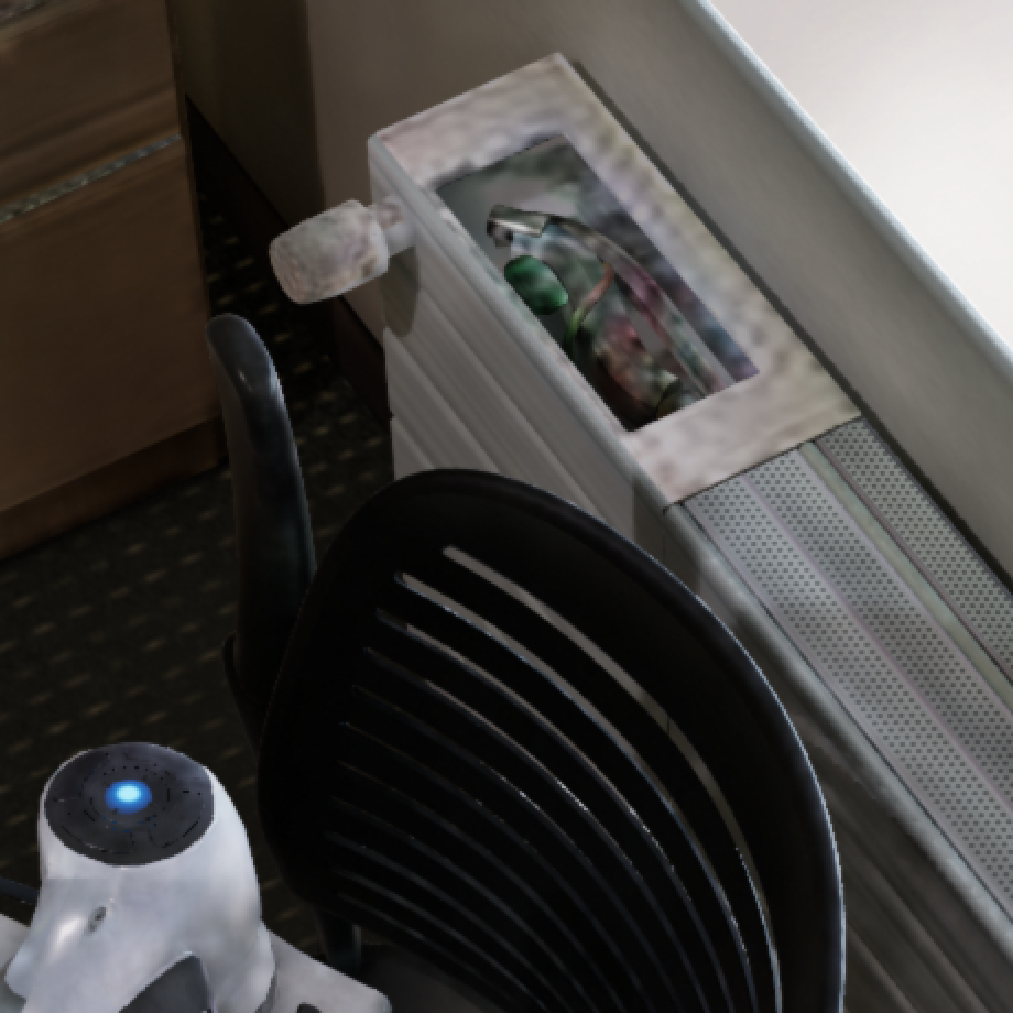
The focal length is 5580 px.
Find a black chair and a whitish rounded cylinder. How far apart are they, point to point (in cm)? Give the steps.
Black chair: pixel (608, 970), depth ≈ 252.7 cm
Whitish rounded cylinder: pixel (349, 236), depth ≈ 294.6 cm
Gap in the image plane ≈ 39.8 cm
Depth gap = 294.6 - 252.7 = 41.9 cm
Total distance = √(gap in the image plane² + depth gap²) = √(39.8² + 41.9²) = 57.8 cm
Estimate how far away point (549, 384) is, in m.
2.877
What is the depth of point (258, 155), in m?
3.631
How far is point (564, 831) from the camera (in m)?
2.518
